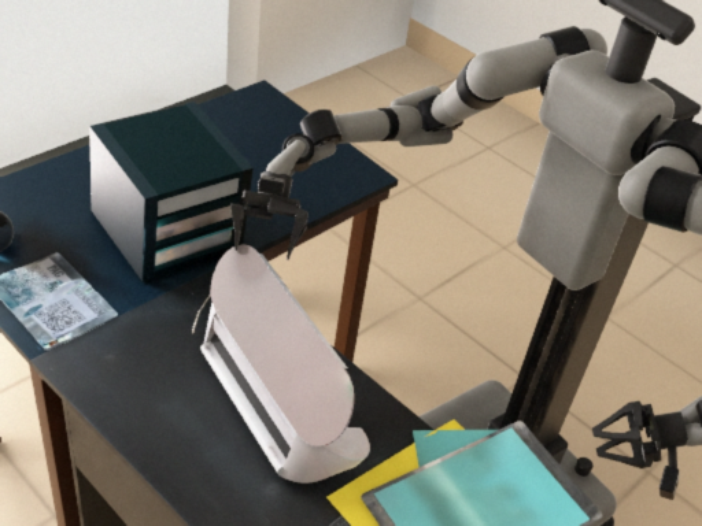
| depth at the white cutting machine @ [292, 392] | 1.48 m. |
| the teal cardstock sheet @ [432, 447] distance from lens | 1.61 m. |
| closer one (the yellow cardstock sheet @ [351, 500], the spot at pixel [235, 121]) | The yellow cardstock sheet @ [351, 500]. |
